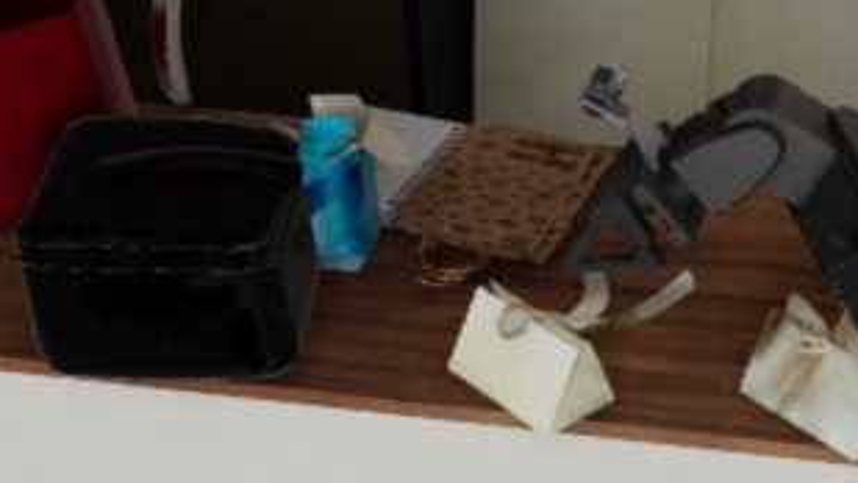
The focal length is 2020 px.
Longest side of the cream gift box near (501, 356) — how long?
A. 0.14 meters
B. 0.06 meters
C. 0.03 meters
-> A
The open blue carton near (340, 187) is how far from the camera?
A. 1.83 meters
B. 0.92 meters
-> A
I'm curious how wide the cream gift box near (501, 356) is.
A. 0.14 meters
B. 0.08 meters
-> B
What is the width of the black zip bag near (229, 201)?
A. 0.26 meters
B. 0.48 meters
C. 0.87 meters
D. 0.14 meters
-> A
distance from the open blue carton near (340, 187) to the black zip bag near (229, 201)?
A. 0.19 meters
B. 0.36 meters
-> A
